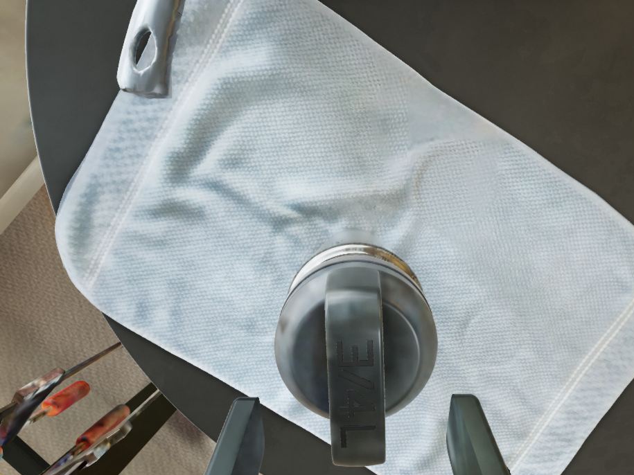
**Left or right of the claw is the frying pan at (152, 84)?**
The frying pan at (152, 84)? left.

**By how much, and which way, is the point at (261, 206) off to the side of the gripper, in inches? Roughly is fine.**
Best guess: 4 inches to the left.

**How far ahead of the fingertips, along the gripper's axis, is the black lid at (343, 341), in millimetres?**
19 millimetres from the fingertips.

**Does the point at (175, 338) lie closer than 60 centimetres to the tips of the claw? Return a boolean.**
true

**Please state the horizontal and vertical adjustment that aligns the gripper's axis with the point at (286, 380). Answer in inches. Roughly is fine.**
In the gripper frame, pointing the fingers straight at the point at (286, 380) calls for a shift of 1 inch to the left and 1 inch down.

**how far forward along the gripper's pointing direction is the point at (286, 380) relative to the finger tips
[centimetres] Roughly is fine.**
The point at (286, 380): 4 centimetres.

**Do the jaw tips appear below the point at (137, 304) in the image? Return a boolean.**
True.

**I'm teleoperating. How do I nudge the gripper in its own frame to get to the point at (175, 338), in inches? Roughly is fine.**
It's 8 inches to the left, 6 inches down and 10 inches forward.

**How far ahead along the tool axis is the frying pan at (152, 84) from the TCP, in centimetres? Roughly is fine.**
24 centimetres forward.

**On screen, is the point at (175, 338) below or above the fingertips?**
In the image, the point at (175, 338) is above the fingertips.

